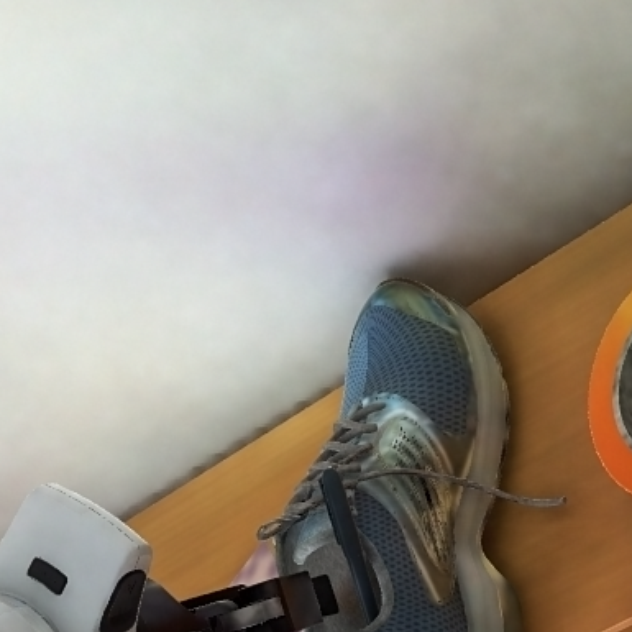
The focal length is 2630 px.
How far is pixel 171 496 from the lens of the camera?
1.638 m

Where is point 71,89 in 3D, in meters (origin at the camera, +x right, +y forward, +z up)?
(-0.122, 1.310, 0.113)

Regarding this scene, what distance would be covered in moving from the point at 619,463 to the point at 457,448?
6.68 inches

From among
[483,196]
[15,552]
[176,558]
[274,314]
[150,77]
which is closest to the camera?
[15,552]

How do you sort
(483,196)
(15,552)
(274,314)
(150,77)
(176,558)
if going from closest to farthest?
(15,552), (150,77), (483,196), (274,314), (176,558)

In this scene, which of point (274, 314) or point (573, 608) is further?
point (274, 314)

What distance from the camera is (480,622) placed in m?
1.335

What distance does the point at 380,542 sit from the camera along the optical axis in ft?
4.335

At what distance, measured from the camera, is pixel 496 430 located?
139.6 cm

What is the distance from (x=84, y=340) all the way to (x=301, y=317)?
12.6cm

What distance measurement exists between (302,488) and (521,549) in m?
0.118

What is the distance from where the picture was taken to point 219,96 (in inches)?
51.88

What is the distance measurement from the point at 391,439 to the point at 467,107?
0.178 meters

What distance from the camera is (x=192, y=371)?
5.054ft

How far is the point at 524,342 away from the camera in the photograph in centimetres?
141.8

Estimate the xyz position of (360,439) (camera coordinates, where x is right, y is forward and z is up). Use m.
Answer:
(0.023, 1.378, -0.065)

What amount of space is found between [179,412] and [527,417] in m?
0.268

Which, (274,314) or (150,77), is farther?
(274,314)

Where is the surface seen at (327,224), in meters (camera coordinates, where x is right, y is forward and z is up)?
(0.006, 1.415, 0.050)

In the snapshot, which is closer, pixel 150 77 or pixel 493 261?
pixel 150 77

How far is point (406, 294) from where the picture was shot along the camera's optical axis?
1.431m

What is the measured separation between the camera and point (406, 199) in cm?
139.8

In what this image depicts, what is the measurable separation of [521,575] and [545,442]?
7.2 cm
